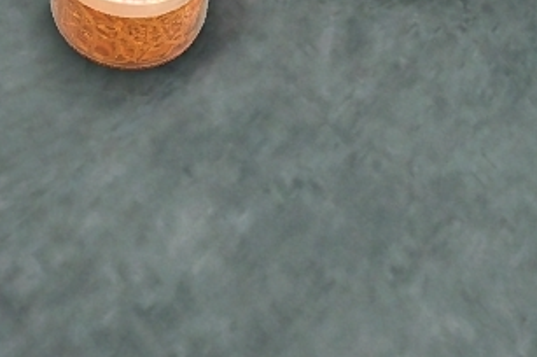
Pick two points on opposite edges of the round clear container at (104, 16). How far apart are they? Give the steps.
Actual size ≈ 7.4 cm
Opposite edges: (52, 14), (202, 22)
Size in the image = √((202 − 52)² + (22 − 14)²) = 150 px
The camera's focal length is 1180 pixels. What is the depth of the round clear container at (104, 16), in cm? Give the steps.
Depth = focal length × actual size / size in the image = 1180 × 7.4 / 150 = 58.2 cm
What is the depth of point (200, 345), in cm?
52.7
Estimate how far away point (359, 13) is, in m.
0.630
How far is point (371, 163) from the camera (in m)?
0.585
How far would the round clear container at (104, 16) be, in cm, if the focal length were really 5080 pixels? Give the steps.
Depth = focal length × actual size / size in the image = 5080 × 7.4 / 150 = 250.6 cm
